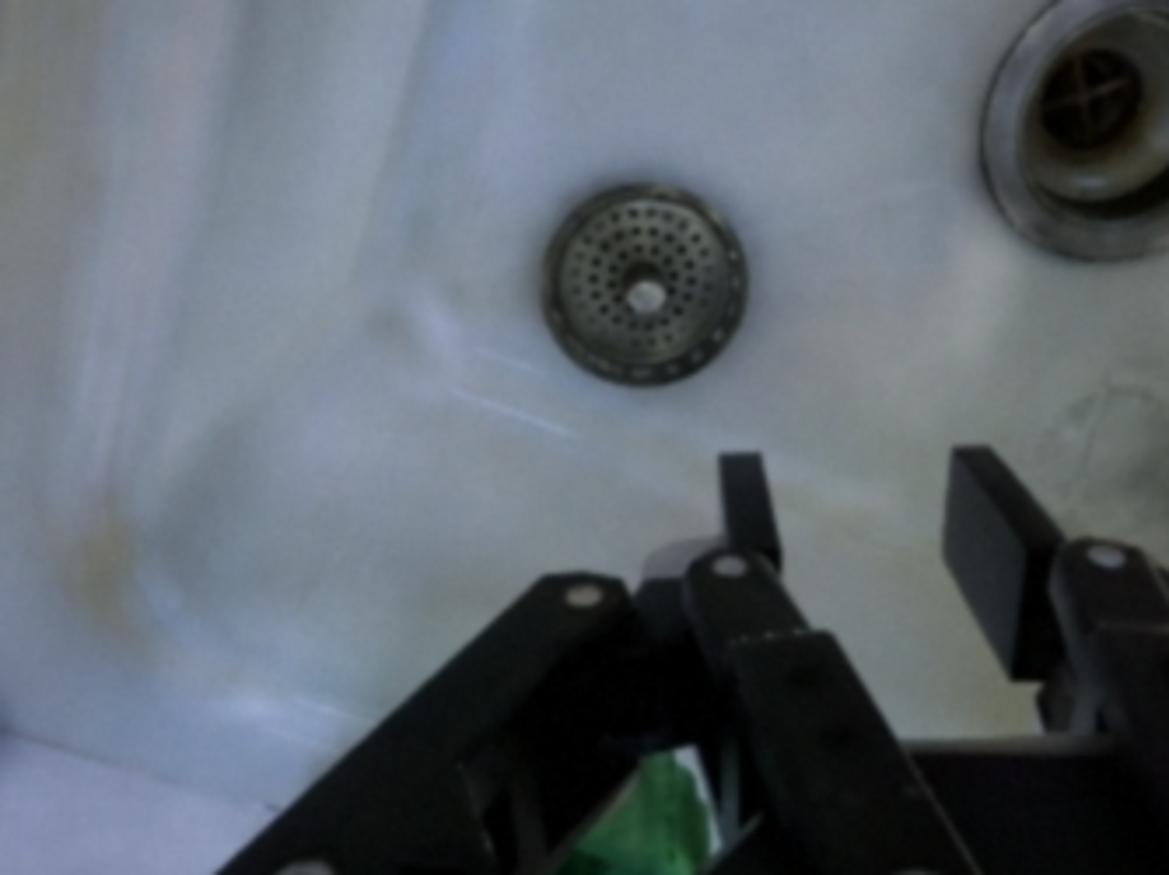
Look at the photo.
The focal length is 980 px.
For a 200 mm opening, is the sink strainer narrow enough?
Yep.
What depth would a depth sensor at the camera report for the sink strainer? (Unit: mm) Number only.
401
